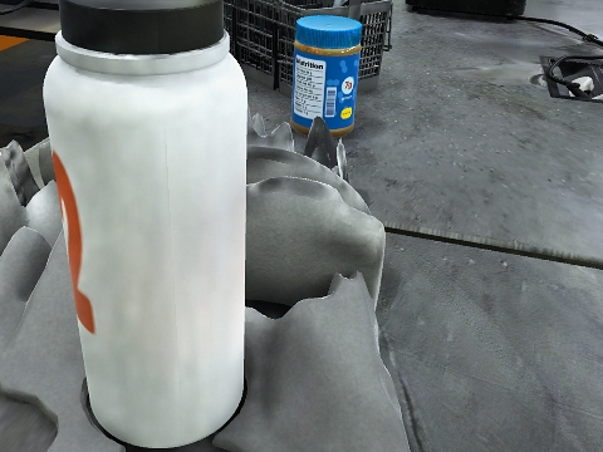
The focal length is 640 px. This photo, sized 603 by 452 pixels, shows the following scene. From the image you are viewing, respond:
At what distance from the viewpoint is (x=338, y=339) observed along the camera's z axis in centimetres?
38.0

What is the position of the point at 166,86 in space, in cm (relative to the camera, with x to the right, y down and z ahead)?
(-5.4, -5.6, 25.5)

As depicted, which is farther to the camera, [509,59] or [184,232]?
[509,59]

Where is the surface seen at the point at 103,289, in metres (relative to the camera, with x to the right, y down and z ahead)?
(-0.093, 0.030, 0.298)

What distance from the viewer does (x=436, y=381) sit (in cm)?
42.0

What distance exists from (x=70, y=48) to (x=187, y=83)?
4.8cm

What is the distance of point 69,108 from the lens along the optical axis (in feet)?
0.844

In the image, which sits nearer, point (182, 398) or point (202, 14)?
point (202, 14)

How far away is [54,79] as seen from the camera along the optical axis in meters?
0.264

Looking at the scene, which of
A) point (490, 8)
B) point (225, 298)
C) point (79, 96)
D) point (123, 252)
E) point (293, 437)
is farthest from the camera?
point (490, 8)

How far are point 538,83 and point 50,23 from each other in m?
0.827

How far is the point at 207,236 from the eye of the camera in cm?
29.3

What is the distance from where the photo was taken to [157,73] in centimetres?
25.3

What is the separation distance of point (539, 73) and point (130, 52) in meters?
0.903

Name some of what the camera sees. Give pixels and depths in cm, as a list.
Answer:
- white water bottle [122,206]: 27.2 cm
- blue jar lid [309,28]: 68.5 cm
- peanut butter jar [315,74]: 70.4 cm

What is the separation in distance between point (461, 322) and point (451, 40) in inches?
32.37

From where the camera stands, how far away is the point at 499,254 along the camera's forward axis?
1.832 ft

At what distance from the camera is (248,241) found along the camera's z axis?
1.390ft
